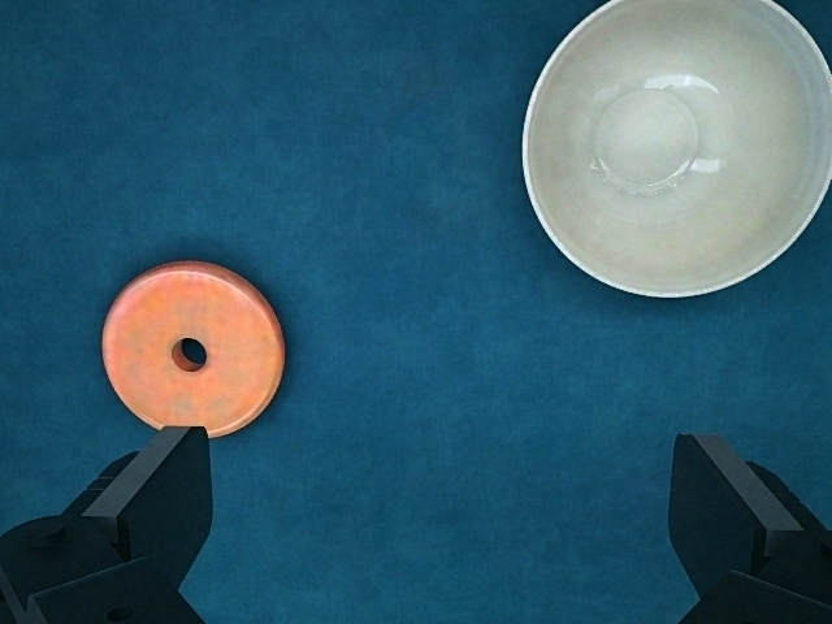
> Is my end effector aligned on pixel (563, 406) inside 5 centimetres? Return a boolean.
False
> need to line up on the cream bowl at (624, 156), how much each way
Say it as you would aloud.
Right eight centimetres, up five centimetres.
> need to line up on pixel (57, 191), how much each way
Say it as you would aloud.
Left eighteen centimetres, up three centimetres.
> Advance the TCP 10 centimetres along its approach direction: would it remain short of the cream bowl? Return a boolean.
True
